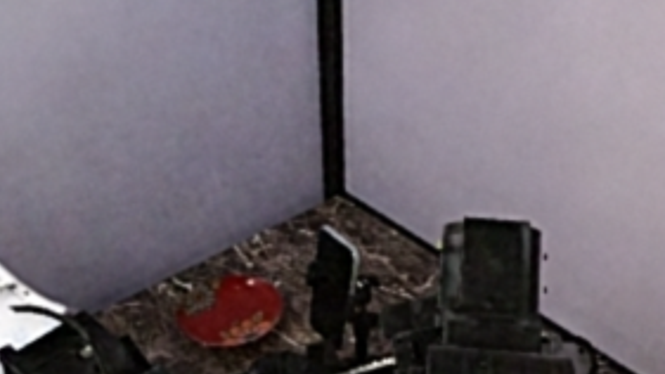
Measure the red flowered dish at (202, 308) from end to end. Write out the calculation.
True size: about 15.5 cm
Edge pixels: (175, 311), (281, 311)
Size in the image = 281 - 175 = 106 px
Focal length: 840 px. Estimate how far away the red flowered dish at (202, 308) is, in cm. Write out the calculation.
Depth = focal length * true size / size in the image = 840 * 15.5 / 106 = 122.8 cm
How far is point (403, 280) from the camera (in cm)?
133.1
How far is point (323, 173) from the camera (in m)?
1.567
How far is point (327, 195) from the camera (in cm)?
159.2
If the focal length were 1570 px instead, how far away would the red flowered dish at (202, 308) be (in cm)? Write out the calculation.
Depth = focal length * true size / size in the image = 1570 * 15.5 / 106 = 229.6 cm
